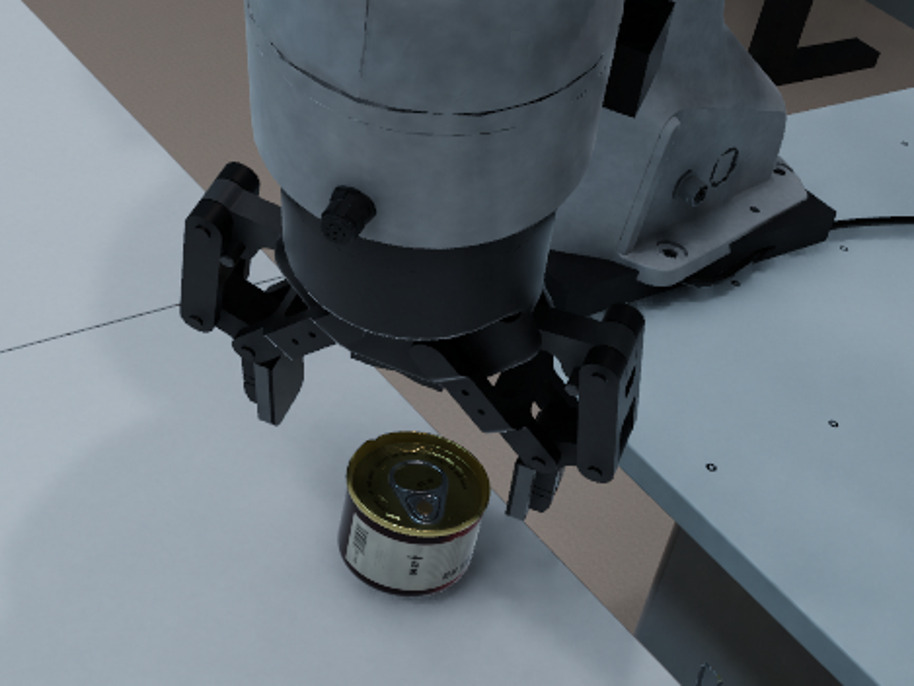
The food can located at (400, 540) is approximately 5 centimetres in width.
